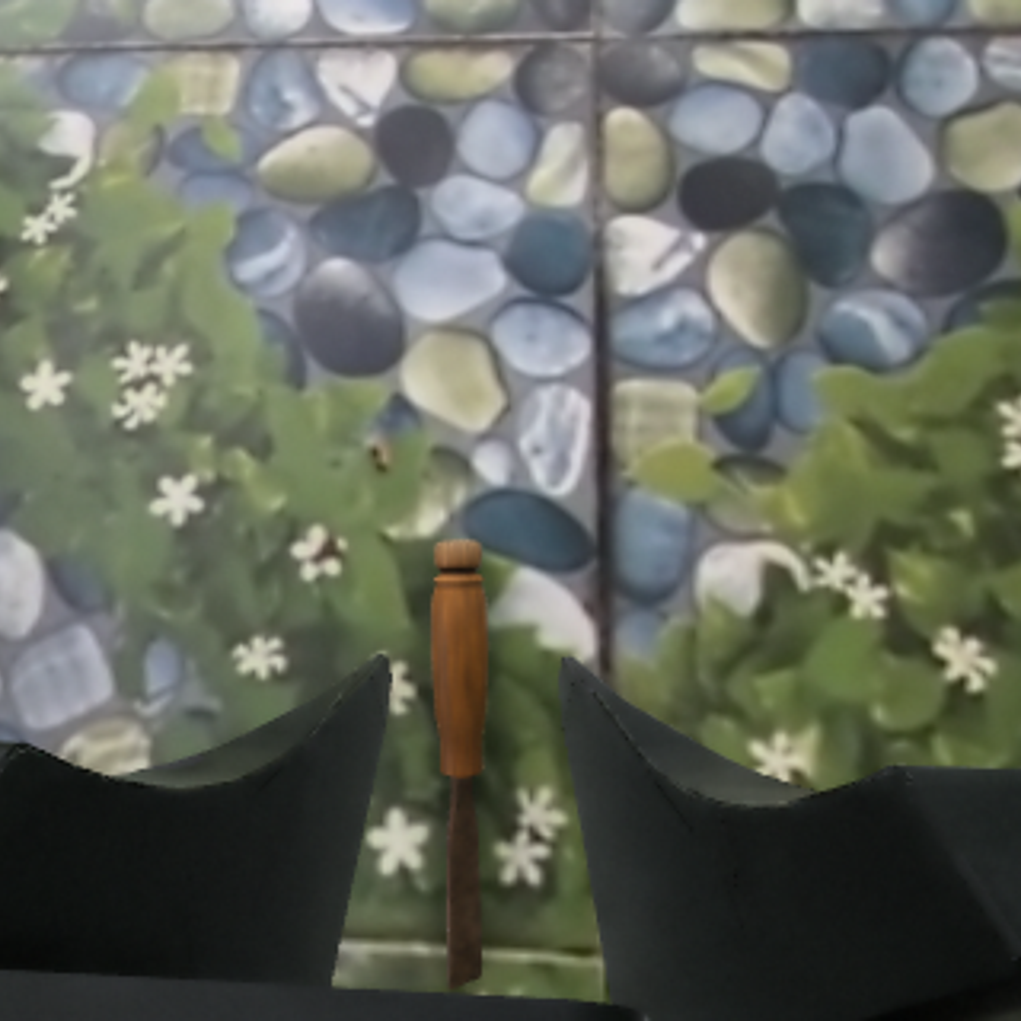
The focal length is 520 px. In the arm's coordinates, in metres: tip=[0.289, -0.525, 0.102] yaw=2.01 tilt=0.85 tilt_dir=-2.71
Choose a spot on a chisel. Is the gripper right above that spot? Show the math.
Chisel: pixel (448, 652)
Going straight down, the gripper lands at: (476, 637)
Offset right in the picture ~ -0.009 m
Offset up in the picture ~ -0.006 m
Picture right, in the arm's axes = (cos(yaw), sin(yaw)) = (cos(2.01), sin(2.01)) = (-0.425, 0.905)
Picture up, in the arm's axes = (-sin(yaw), cos(yaw)) = (-0.905, -0.425)
Move = offset right * picture right + offset up * picture up = -0.009 * (-0.425, 0.905) + (-0.006) * (-0.905, -0.425) = (0.009, -0.006) m
New position = tip + move = (0.289, -0.525) + (0.009, -0.006) = (0.298, -0.531) m
Distance to move = sqrt(0.009**2 + (-0.006)**2) = 0.011 m
Lined up (within 0.02 m)? 0.011 < 0.02, so yes
